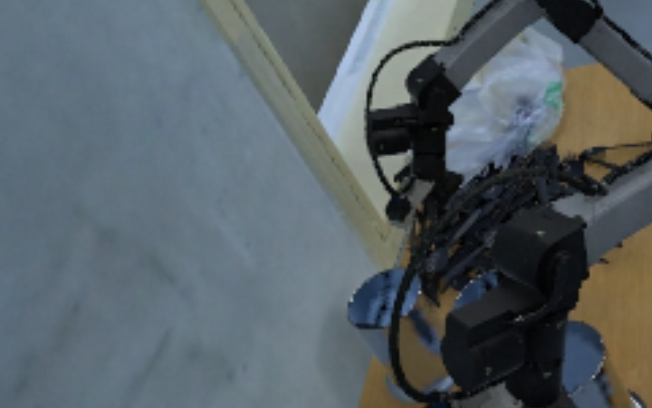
**how far away is pixel <566, 164> from the camera in this shot
Answer in m. Just the number.**
1.81

**Who is nearer to the camera, pixel <555, 93> or pixel <455, 93>?**
pixel <455, 93>

**Ranking pixel <422, 191> and pixel <474, 349> by distance from the camera, which comes out farther?**
pixel <422, 191>

